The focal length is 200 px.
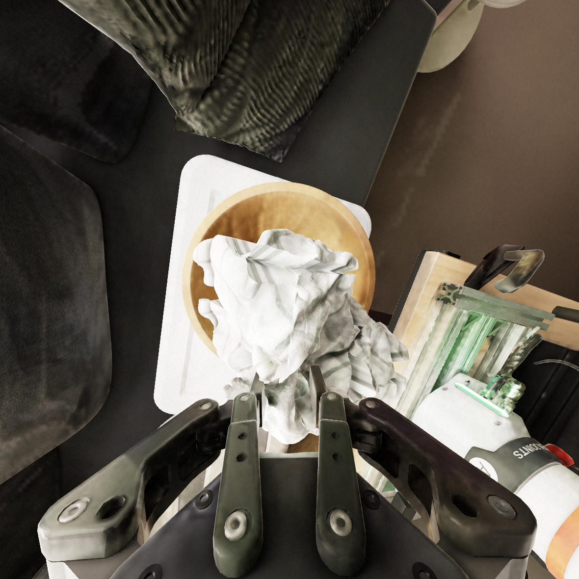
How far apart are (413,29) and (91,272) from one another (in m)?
0.94

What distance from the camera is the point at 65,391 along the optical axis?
368 mm

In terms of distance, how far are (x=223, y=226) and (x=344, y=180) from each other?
1.390 ft

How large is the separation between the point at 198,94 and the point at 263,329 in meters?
0.44

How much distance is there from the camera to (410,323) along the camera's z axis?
1.263 ft

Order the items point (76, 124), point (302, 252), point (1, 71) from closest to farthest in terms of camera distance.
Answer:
1. point (302, 252)
2. point (1, 71)
3. point (76, 124)

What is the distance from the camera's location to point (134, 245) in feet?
1.62

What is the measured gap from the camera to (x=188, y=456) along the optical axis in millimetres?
93

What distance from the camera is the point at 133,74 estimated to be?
1.286 feet

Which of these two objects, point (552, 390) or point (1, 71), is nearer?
point (1, 71)

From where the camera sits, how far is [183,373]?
0.46 m

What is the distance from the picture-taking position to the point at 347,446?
0.226ft

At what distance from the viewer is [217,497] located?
59 mm

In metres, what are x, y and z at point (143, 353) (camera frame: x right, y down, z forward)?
(-0.402, 0.178, 0.555)

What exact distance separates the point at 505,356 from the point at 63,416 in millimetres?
912

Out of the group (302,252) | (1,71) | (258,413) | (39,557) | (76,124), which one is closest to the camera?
(258,413)

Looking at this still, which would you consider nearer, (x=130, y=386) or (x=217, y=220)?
(x=217, y=220)

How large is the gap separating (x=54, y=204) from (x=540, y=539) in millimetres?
786

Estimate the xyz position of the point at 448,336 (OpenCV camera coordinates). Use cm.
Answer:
(29.3, 8.9, 37.3)

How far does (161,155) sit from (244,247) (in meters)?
0.46

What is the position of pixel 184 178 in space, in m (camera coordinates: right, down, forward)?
(-0.190, -0.199, 0.381)

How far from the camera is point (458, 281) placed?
1.275ft

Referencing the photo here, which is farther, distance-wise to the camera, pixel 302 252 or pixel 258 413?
pixel 302 252
